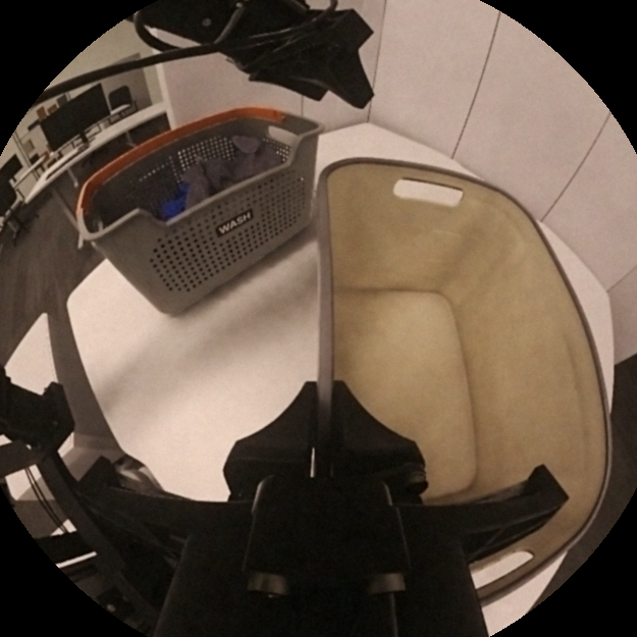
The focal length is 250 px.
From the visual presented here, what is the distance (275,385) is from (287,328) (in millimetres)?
84

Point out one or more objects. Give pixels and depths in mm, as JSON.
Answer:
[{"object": "grey plastic basket", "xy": [117, 227], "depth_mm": 179}]

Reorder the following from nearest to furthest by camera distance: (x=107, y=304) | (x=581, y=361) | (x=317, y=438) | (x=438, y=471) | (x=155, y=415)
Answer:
(x=317, y=438) < (x=581, y=361) < (x=438, y=471) < (x=155, y=415) < (x=107, y=304)

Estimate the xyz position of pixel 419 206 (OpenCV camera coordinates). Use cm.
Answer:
(11.4, -12.7, 24.5)

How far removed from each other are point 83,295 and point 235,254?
0.392m

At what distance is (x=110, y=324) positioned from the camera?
0.338 meters

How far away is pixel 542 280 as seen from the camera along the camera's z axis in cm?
18.4

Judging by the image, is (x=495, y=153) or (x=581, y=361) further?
(x=495, y=153)

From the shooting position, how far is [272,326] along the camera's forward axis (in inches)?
13.82

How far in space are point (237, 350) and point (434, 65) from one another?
1010mm

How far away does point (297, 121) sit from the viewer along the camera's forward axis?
0.324 meters

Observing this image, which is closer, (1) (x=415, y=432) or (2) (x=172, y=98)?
(1) (x=415, y=432)

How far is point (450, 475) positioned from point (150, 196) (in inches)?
27.45

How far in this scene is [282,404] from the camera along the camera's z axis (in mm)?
301

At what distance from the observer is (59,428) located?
207 millimetres

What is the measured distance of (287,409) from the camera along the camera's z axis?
91 millimetres

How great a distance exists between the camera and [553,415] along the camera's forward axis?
15.3cm

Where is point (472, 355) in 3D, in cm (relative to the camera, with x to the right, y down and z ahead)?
(22.3, 5.3, 30.9)
